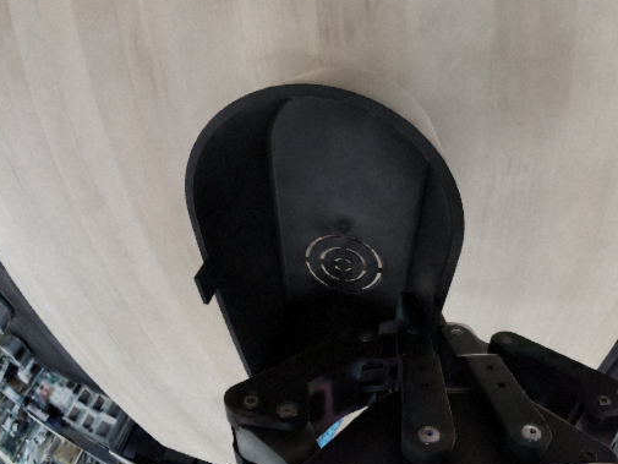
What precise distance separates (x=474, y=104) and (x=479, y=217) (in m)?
0.07

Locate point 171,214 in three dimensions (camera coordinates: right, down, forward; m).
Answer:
(-0.106, -0.015, 0.259)

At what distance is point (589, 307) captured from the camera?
199 millimetres

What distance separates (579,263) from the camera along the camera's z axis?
0.602 feet

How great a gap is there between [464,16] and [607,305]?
8.81 inches

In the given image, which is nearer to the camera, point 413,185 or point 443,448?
point 443,448

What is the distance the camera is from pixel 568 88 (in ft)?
0.44

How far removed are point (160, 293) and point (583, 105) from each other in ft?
1.20

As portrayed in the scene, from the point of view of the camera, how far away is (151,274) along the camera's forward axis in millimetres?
313

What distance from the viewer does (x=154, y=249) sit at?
28.9 cm

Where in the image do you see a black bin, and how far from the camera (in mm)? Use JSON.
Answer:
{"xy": [273, 179], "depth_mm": 175}

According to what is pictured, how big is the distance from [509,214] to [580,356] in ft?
0.56

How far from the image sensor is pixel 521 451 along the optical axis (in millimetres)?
57

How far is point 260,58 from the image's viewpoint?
0.571 ft

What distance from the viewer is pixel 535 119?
149 mm

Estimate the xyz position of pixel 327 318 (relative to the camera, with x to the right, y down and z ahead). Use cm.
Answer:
(1.1, 5.1, 20.5)

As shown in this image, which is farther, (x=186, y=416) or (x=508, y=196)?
(x=186, y=416)

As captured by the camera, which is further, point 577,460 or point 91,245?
point 91,245
